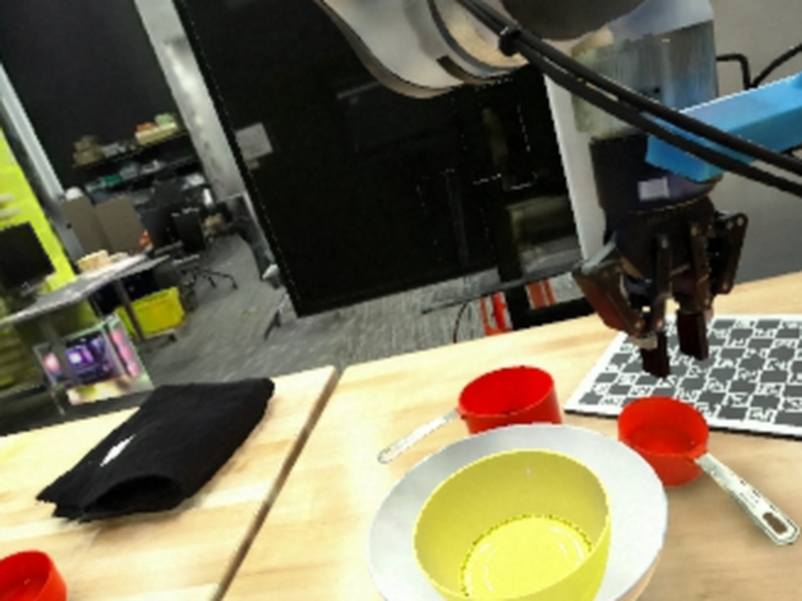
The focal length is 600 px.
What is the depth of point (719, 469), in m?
0.40
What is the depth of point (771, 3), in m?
0.73
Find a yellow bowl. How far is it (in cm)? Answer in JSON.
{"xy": [530, 523], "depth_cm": 40.0}
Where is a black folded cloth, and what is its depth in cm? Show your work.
Pixel: (145, 455)
Opposite edges: (82, 524), (246, 377)
Apparent size = sqrt((246 - 82)**2 + (524 - 377)**2) = 220 px
Actual size ~ 24.9 cm
Distance = focal length * actual size / apparent size = 600 * 24.9 / 220 = 67.9 cm
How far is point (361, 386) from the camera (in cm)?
75.8
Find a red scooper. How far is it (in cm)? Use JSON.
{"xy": [499, 403], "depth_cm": 59.2}
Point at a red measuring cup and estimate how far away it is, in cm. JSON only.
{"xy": [675, 430], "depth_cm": 47.6}
